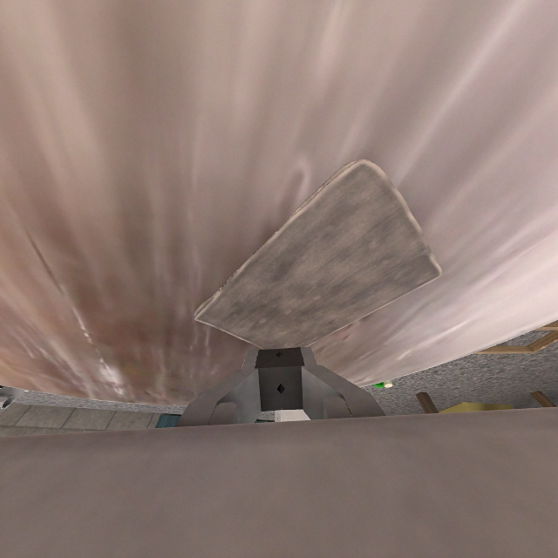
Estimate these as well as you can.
* **the point at <165, 10> z-depth:** 1.5 in.
* **the point at <78, 245> z-depth:** 2.9 in.
* **the point at <223, 26> z-depth:** 1.6 in.
